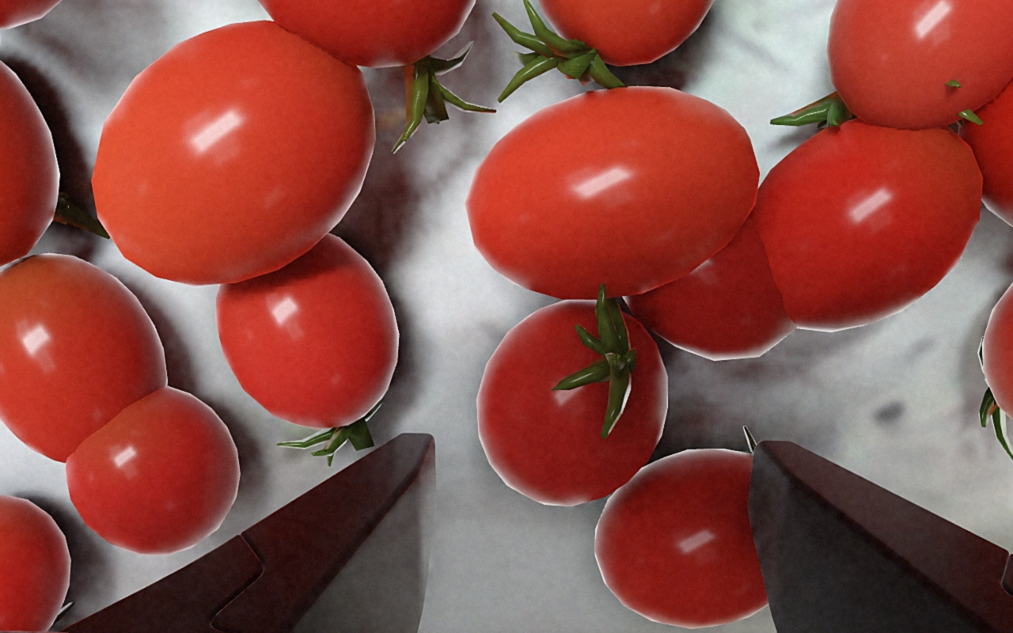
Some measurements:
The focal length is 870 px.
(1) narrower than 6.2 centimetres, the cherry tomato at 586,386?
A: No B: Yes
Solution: B
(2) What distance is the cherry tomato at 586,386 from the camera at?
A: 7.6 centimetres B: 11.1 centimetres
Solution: B
